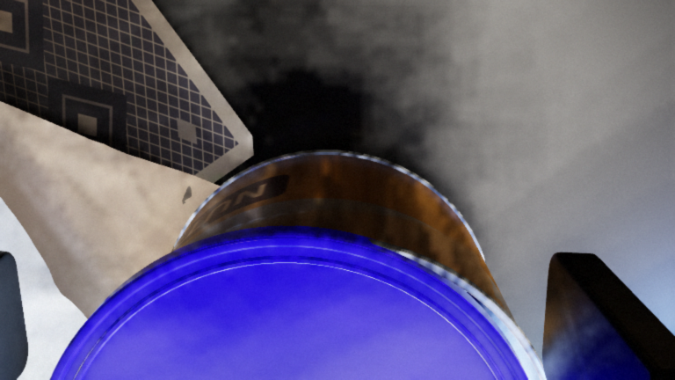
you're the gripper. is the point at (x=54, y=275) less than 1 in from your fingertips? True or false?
false

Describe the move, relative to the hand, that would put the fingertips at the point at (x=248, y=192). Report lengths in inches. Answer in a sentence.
The move is 0.4 in left, 0.3 in up and 1.0 in forward.

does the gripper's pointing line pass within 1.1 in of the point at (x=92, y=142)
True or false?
false

